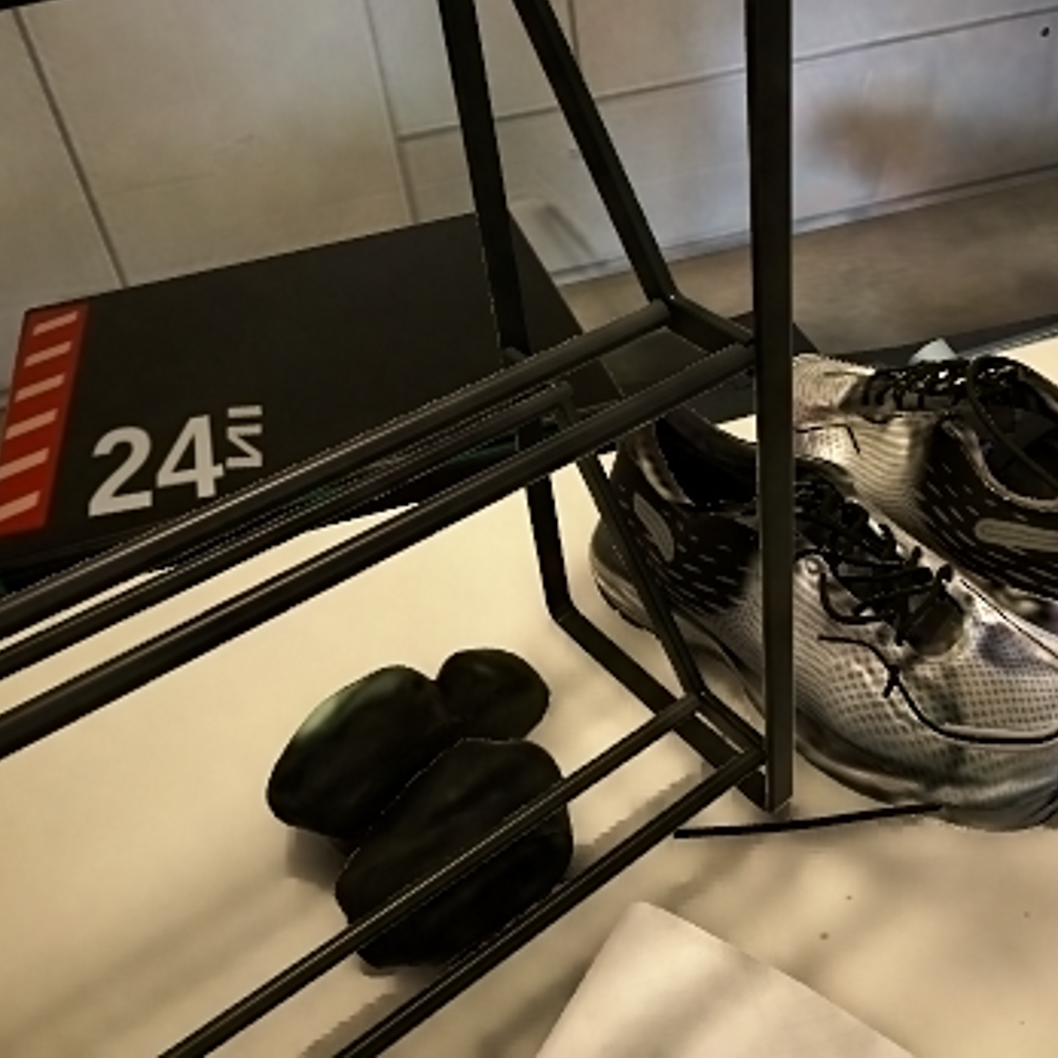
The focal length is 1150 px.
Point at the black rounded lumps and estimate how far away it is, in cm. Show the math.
Location: (413, 711)
Opposite edges: (278, 820), (516, 655)
Size in pixels = sqrt((516 - 278)^2 + (820 - 655)^2) = 290 px
Real size: about 12.9 cm
Depth = focal length * real size / size in pixels = 1150 * 12.9 / 290 = 51.2 cm
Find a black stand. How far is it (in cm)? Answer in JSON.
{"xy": [772, 315], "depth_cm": 35.5}
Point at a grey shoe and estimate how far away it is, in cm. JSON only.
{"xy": [971, 705], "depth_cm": 49.0}
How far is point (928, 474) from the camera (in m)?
0.591
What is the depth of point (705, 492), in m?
0.631
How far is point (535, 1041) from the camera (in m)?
0.438
